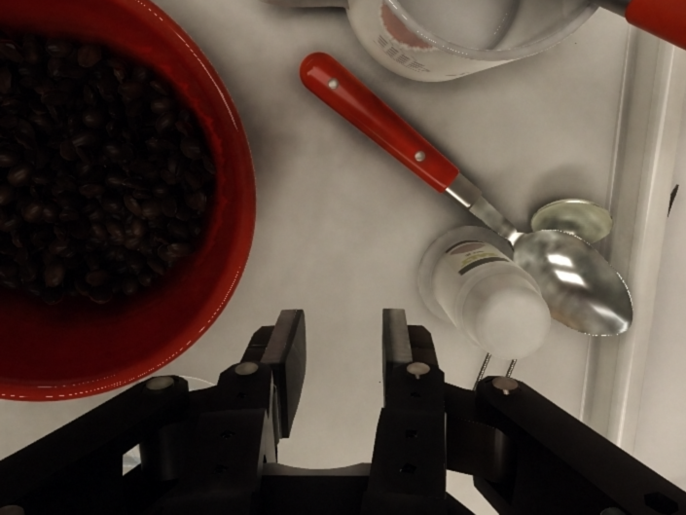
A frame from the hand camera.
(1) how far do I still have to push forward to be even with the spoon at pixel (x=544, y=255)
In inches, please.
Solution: 4.1 in ahead.
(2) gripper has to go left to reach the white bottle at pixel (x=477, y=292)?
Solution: No.
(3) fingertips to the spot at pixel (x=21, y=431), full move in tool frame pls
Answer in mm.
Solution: Shift 163 mm to the left, 88 mm down and 80 mm forward.
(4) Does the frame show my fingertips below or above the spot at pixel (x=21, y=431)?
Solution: In the frame, the fingertips are above the spot at pixel (x=21, y=431).
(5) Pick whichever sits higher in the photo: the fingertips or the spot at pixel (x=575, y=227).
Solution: The spot at pixel (x=575, y=227) is higher in the photo.
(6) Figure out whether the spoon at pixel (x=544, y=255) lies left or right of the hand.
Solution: The spoon at pixel (x=544, y=255)? right.
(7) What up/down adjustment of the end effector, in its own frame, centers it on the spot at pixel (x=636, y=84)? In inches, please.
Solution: It's 3.0 in up in the gripper's frame.
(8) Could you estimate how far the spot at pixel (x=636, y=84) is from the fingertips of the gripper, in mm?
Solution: Around 189 mm, I'd say.
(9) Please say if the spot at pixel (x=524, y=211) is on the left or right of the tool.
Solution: My answer: right.
